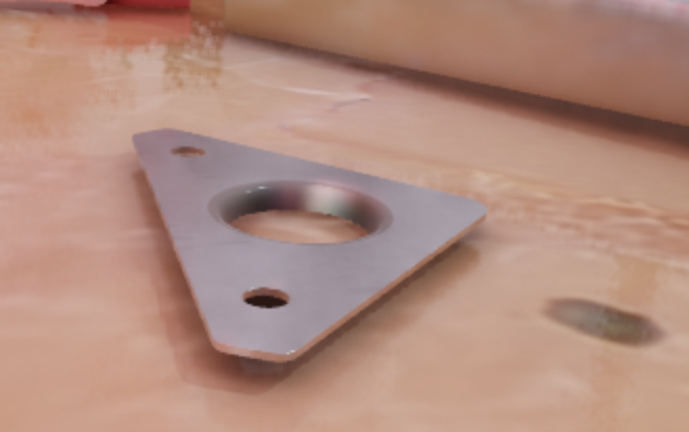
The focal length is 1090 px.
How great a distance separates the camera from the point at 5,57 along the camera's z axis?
411mm

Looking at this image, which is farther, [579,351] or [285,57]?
[285,57]

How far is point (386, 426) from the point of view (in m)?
0.186

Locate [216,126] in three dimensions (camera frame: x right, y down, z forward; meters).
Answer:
(-0.041, -0.028, 0.346)

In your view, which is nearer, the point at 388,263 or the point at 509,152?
the point at 388,263

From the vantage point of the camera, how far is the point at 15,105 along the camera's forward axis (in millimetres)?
351

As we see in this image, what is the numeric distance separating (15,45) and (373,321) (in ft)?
0.866

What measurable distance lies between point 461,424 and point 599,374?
0.036 metres

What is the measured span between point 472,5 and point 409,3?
0.091 ft

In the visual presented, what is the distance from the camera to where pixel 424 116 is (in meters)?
0.376

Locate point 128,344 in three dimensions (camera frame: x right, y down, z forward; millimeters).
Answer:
(-41, 25, 206)

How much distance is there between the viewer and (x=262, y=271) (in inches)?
8.80

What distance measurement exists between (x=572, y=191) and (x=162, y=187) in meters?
0.118

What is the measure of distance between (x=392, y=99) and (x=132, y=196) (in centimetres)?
13.9

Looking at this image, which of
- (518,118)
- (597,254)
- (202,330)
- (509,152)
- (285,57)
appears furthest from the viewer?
(285,57)

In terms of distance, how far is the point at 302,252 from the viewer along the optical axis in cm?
23.5

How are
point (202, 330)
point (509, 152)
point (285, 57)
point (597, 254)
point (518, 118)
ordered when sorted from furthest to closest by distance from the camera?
point (285, 57), point (518, 118), point (509, 152), point (597, 254), point (202, 330)

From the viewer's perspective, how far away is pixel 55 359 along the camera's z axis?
198 millimetres

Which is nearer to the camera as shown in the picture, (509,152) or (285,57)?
(509,152)

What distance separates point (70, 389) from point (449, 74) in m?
0.259

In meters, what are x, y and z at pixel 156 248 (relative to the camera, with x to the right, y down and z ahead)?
(-0.044, 0.007, 0.250)

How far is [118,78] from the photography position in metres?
0.394

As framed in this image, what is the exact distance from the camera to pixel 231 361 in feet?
0.666
